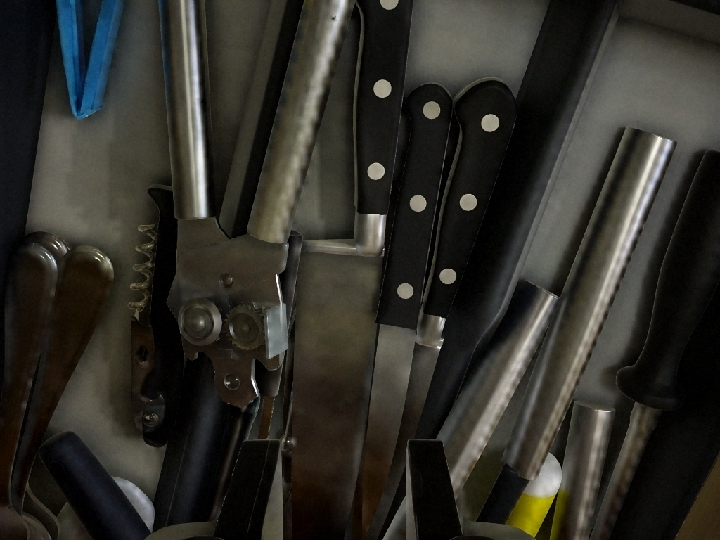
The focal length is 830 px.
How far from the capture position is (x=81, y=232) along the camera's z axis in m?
0.373

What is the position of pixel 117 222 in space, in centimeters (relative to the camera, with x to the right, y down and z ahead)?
(-10.8, -2.1, 37.1)

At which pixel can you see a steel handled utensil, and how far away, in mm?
(547, 399), 360 mm

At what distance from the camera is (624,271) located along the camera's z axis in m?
0.346

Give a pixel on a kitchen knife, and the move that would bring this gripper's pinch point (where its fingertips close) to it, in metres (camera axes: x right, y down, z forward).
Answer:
(318, 500), offset (-0.017, 0.070, 0.245)

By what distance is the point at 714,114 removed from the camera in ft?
1.125

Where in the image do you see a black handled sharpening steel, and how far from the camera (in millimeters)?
(700, 251), 339 millimeters

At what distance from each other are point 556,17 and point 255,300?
0.538ft

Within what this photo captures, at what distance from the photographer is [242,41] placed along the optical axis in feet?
1.119

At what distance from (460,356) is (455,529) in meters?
0.252

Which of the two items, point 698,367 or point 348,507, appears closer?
point 698,367

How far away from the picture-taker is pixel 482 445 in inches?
14.43

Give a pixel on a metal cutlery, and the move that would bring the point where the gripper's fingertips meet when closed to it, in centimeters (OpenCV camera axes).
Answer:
(81, 274), offset (-12.1, -4.0, 21.2)

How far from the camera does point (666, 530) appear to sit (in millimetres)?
364

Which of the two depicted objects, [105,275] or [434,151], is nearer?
[434,151]

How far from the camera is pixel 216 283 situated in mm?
342

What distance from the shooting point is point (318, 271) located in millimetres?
361

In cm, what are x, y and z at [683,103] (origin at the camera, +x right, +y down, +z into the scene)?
(13.3, -6.9, 34.2)

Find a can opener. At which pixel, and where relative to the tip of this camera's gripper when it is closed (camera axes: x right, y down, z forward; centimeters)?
(235, 283), offset (-4.8, -3.6, 18.1)

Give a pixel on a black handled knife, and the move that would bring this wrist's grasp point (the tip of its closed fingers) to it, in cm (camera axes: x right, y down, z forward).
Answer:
[399,289], offset (2.0, -3.3, 19.9)

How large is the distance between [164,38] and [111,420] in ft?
0.623

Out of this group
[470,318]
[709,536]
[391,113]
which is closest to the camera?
[391,113]

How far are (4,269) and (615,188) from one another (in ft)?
0.876
